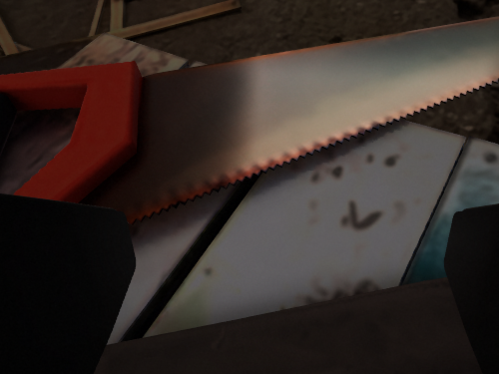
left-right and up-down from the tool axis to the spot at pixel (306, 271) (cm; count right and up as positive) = +0.5, -9.8
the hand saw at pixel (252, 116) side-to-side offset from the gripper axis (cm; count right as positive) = -2.2
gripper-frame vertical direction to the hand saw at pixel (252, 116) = down
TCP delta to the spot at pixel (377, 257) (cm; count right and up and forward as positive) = +3.4, -9.3, +8.9
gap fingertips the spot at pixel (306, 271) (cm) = 13.1
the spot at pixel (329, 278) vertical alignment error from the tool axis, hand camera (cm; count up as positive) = -9.8
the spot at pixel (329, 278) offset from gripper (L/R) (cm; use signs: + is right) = +1.4
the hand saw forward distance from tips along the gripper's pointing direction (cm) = 16.8
